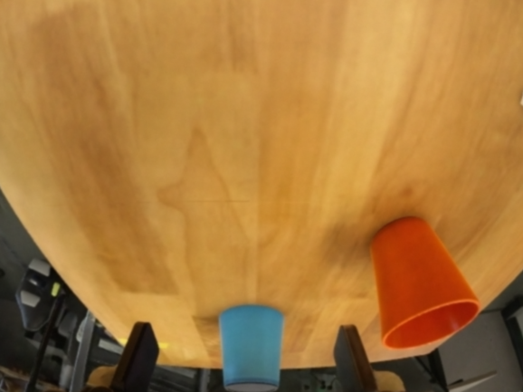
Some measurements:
Question: How far should you strafe to line up with the blue cup seen at (263, 345)?
Answer: That's 1.2 cm right.

Question: The distance from the gripper fingertips to the orange cup seen at (408, 305) is what?
Answer: 10.2 cm in a straight line.

Question: in my own camera frame should I move up or down so I'm pointing straight at the blue cup seen at (263, 345)
Answer: Down, as the camera sees it.

Question: how far left right up down to get on the spot at (42, 165)
Answer: Shift it 15.2 cm left and 6.8 cm up.

